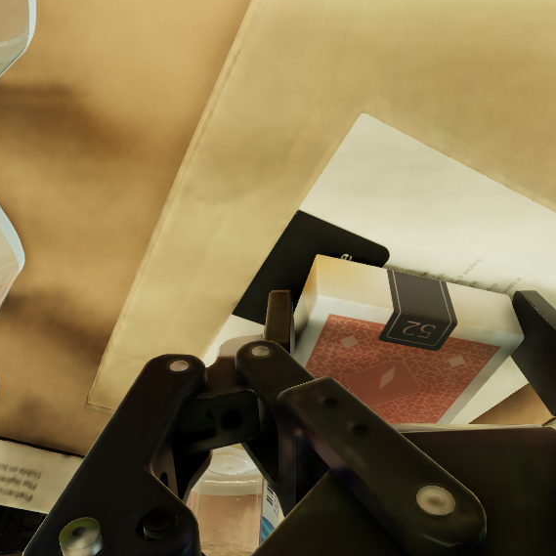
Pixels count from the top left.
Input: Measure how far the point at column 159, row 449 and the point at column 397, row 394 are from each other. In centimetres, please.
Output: Roughly 10.0cm.
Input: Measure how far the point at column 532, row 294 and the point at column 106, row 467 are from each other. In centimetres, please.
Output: Roughly 12.8cm.
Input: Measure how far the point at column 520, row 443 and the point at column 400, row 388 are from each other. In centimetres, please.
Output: Roughly 7.8cm.
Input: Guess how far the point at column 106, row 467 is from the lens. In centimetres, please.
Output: Looks like 8.4cm.
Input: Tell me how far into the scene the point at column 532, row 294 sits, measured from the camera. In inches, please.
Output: 5.9in or so.
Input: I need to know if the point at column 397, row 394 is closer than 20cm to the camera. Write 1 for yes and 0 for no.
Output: 1
